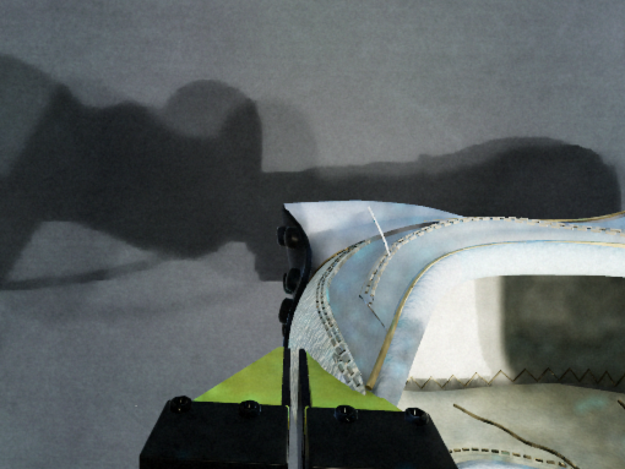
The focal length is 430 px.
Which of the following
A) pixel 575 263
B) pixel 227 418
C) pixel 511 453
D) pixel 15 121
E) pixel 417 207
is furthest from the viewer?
pixel 15 121

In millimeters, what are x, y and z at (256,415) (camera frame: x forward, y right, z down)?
(72, -9, 29)

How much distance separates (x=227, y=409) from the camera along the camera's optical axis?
74 millimetres

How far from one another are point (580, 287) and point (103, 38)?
0.352 metres

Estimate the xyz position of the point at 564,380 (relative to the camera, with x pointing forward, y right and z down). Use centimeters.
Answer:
(18.9, 10.2, 5.8)

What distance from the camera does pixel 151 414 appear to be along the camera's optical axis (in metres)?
0.375

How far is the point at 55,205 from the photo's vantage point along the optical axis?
0.338 m

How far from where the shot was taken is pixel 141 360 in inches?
14.41

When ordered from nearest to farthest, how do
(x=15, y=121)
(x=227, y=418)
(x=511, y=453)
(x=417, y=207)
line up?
(x=227, y=418), (x=511, y=453), (x=417, y=207), (x=15, y=121)

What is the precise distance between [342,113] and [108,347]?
0.277 meters

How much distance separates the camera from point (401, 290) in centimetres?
10.9

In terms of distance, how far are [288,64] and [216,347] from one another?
24.2cm

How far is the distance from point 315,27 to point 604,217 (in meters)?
0.245

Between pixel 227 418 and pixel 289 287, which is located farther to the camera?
pixel 289 287

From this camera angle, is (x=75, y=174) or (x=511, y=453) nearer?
(x=511, y=453)

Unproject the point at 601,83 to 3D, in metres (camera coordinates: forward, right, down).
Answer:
(0.345, 0.225, -0.119)

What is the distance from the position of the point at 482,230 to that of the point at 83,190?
31.7 centimetres

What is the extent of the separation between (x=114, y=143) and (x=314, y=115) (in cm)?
16.4

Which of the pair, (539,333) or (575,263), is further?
(539,333)

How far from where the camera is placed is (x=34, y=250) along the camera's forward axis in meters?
0.344

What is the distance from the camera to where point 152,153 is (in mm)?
335

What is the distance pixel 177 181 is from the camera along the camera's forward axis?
1.117 feet

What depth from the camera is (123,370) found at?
0.367m
